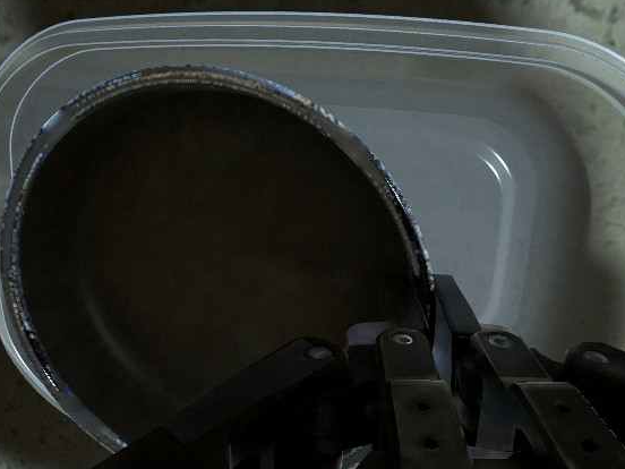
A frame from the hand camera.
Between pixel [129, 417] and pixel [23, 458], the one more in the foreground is pixel [129, 417].
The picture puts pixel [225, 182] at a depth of 186 mm.
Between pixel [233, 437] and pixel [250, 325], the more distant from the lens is pixel [250, 325].
